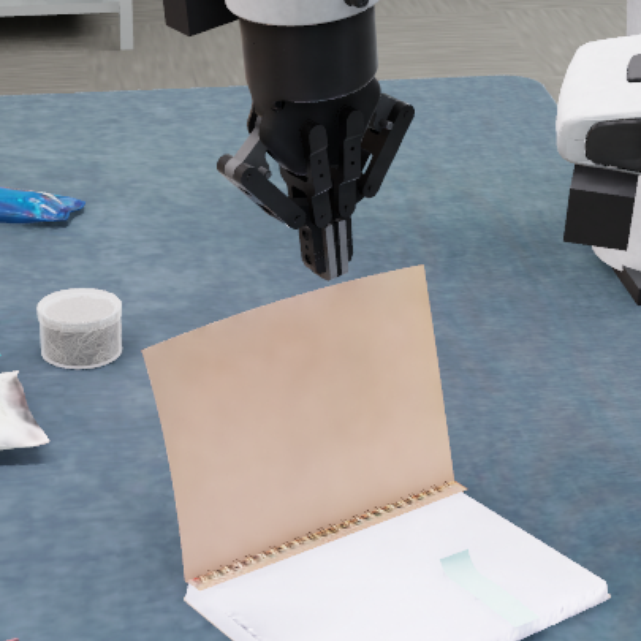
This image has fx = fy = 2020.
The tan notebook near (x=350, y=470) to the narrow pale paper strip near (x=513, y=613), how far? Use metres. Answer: 0.15
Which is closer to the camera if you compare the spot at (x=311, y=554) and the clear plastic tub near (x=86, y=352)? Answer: spot at (x=311, y=554)
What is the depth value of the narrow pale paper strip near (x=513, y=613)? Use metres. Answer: 1.19
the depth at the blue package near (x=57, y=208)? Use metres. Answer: 1.76
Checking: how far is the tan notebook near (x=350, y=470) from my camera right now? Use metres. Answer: 1.28
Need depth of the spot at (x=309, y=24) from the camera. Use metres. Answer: 1.07
